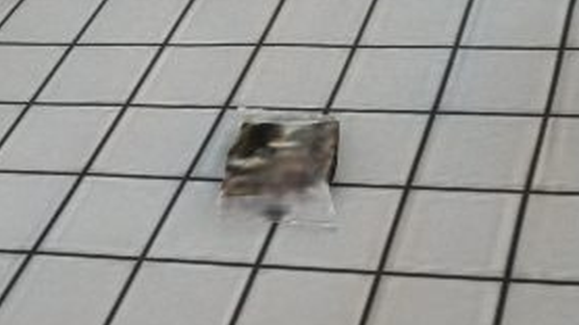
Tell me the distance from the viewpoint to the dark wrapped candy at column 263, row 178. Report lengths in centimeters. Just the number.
55.0

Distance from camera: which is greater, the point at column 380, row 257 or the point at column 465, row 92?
point at column 465, row 92

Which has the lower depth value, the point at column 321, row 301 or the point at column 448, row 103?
point at column 321, row 301

